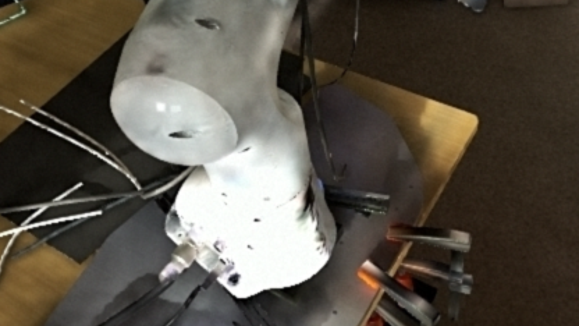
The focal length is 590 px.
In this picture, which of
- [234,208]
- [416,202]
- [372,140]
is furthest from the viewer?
[372,140]

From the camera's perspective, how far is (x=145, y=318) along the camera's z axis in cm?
74.4

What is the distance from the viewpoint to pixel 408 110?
0.91m

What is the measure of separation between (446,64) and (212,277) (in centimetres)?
153.6

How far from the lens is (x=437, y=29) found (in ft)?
6.98

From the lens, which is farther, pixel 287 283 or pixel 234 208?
pixel 287 283

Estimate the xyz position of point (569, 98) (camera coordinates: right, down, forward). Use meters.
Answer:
(0.900, -0.208, 1.833)

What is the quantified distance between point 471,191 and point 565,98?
1.610ft

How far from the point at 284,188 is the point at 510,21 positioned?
179.5 centimetres

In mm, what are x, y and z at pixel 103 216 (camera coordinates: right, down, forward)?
(-264, 77, 862)

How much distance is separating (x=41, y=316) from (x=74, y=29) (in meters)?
0.59

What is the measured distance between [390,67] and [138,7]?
1085 millimetres

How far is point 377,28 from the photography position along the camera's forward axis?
7.150 feet

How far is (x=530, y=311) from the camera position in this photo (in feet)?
4.69

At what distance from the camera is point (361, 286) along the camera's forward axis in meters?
0.72

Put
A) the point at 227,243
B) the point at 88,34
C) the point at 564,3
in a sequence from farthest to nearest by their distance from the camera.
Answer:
the point at 564,3
the point at 88,34
the point at 227,243

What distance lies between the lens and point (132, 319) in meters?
0.74

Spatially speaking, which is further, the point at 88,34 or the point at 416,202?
the point at 88,34

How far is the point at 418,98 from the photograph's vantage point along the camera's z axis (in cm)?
92.2

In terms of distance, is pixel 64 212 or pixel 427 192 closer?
pixel 427 192

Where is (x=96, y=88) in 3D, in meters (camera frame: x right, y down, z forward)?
(-0.328, -0.128, 1.036)

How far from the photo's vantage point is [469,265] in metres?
1.53

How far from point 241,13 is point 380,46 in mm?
1753
